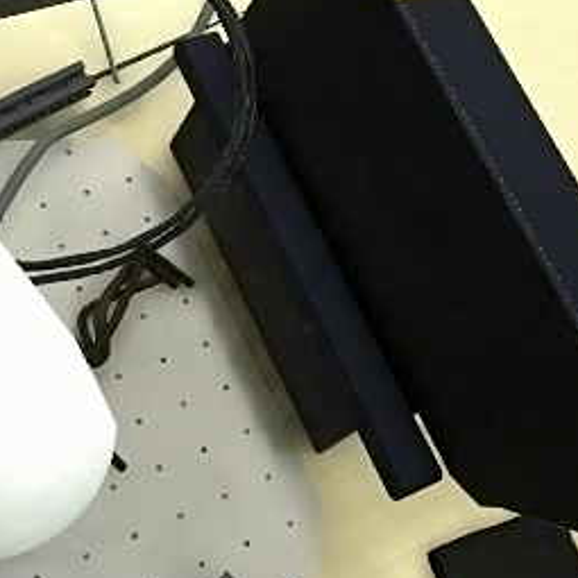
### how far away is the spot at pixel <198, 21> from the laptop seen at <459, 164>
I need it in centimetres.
44.5 cm

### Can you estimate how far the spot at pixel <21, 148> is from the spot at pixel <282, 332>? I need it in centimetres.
26.8 cm

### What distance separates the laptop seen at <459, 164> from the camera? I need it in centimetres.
75.8 cm

